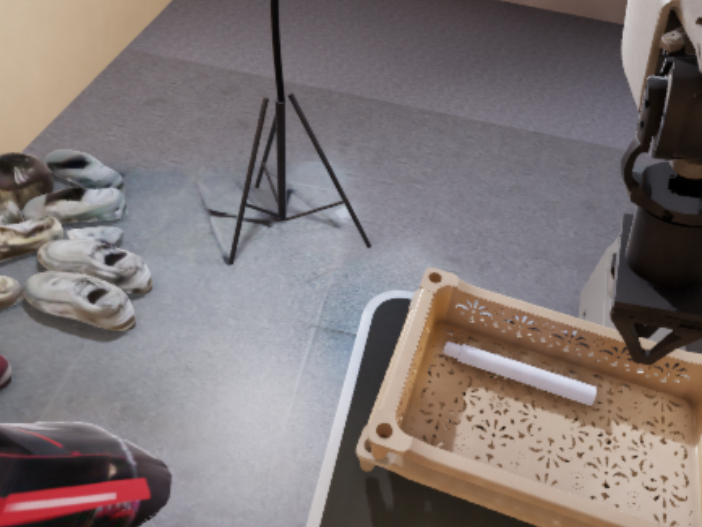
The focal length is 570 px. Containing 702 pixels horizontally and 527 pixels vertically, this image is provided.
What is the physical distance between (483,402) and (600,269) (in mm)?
1042

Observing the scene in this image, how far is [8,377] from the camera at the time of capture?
4.485ft

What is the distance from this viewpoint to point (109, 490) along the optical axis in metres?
0.784

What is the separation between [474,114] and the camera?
87.25 inches

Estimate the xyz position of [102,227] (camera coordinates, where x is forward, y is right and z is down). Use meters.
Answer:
(1.654, -0.674, -0.101)

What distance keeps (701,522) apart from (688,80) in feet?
1.267

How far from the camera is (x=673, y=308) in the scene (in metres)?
0.371

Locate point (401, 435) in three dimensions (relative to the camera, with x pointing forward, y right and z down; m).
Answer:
(0.464, 0.046, 0.139)

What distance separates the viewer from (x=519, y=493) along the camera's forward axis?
444 millimetres

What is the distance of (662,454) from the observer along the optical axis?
1.696 feet

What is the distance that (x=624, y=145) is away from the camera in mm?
2154

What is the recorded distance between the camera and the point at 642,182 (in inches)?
14.32
